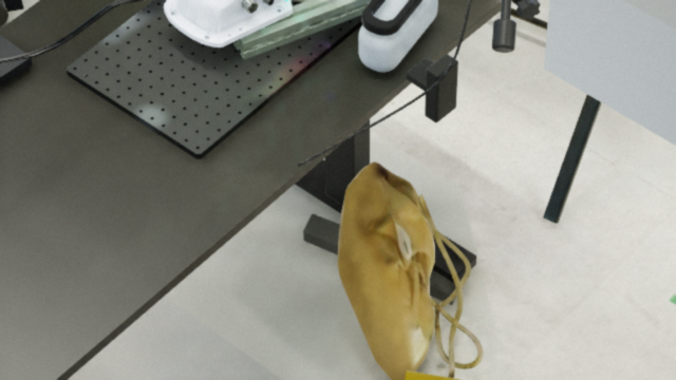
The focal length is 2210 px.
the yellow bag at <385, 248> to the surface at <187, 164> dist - 0.66m.
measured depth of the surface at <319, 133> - 3.57m.
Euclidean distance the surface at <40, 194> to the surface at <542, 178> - 1.31m.
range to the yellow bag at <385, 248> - 4.07m.
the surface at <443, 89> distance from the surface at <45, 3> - 0.71m.
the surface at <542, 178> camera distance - 4.46m.
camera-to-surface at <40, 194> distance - 3.48m.
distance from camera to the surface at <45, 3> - 3.77m.
